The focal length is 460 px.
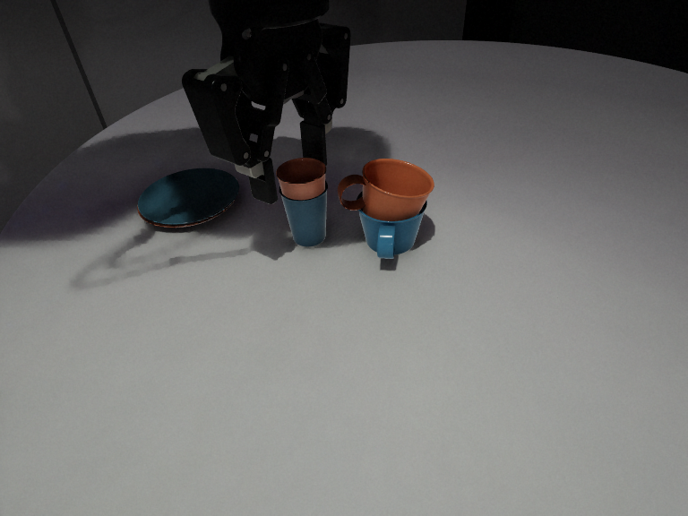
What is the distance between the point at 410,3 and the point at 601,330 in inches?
42.51

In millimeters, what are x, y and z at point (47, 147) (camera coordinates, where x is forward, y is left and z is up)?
(1018, 663, 247)

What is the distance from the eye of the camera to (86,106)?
1.001 meters

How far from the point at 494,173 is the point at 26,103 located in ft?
3.205

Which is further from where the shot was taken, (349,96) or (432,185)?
(349,96)

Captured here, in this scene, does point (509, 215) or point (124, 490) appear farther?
point (509, 215)

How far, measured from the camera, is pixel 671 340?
1.021ft

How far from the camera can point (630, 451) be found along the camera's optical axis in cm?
25.6

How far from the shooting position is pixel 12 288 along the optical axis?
38.2cm

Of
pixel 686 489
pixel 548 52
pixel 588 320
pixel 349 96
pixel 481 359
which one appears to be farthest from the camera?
pixel 548 52

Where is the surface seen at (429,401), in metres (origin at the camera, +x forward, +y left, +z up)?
(0.285, -0.053, -0.090)

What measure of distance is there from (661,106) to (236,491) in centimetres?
65.6

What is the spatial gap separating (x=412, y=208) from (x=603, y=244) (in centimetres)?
17.3

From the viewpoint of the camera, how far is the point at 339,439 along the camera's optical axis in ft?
0.884

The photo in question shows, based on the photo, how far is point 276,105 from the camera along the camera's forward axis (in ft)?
0.984

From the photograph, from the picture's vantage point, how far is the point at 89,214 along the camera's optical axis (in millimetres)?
459

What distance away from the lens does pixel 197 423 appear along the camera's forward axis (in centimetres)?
28.2
